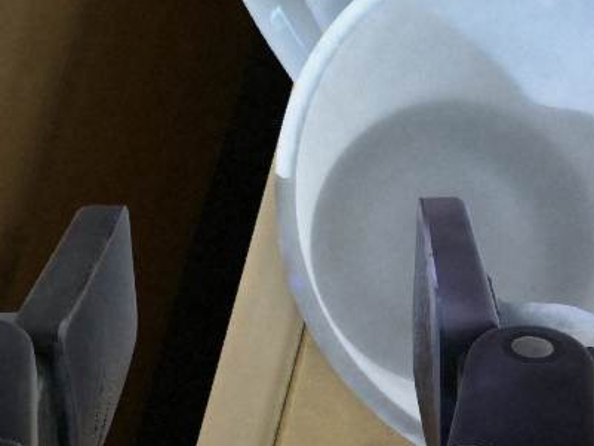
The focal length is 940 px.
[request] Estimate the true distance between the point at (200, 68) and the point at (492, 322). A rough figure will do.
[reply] 0.55 m
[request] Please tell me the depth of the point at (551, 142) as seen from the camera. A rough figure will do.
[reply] 0.24 m
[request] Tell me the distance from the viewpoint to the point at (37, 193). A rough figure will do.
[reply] 0.31 m
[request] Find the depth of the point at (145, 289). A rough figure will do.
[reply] 0.67 m
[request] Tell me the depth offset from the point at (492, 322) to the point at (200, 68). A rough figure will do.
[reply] 0.53 m
